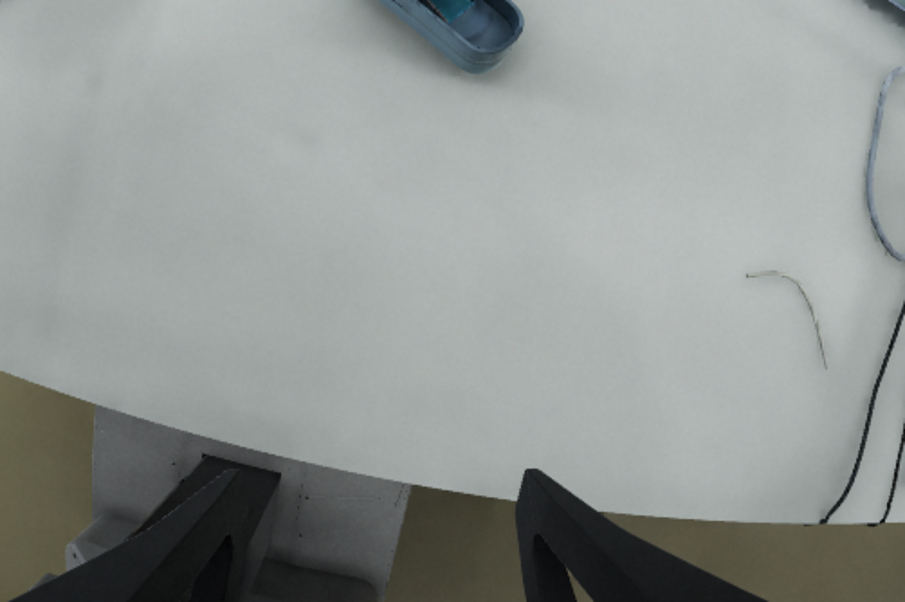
<question>Ignoring left-right and up-down, how far ahead of the fingers along the approach axis is pixel (375, 339) in m?</question>
<answer>0.094 metres</answer>
<question>Ignoring left-right and up-down, how far ahead of the fingers along the approach axis is pixel (116, 38) in m?</question>
<answer>0.140 metres</answer>
<question>Ignoring left-right and up-down, how far ahead of the fingers along the approach axis is pixel (228, 289) in m?</question>
<answer>0.100 metres</answer>
<question>Is the gripper more to the left than pixel (228, 289) is? Reply YES or NO.</question>
<answer>NO</answer>
<question>Align with pixel (116, 38): left or right?</question>
<answer>left</answer>
<question>Which way is pixel (375, 339) from the fingertips, left or right, and how far in m?</question>
<answer>left: 0.003 metres</answer>
